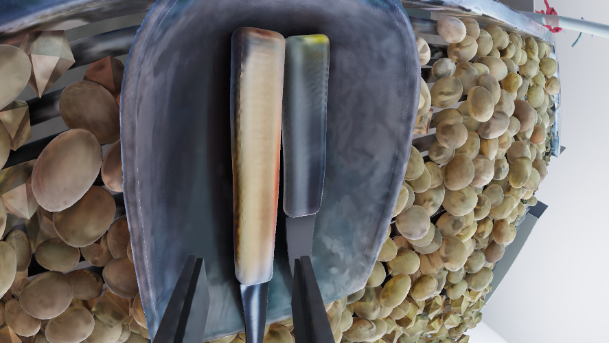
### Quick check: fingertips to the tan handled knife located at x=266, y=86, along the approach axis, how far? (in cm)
6.9 cm

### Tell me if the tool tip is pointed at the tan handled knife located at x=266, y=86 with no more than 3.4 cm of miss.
no

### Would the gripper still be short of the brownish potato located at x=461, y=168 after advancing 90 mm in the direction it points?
yes

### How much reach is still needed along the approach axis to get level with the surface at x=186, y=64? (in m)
0.064 m

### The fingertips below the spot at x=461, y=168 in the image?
yes

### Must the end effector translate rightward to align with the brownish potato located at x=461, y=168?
yes

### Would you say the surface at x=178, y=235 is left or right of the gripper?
left

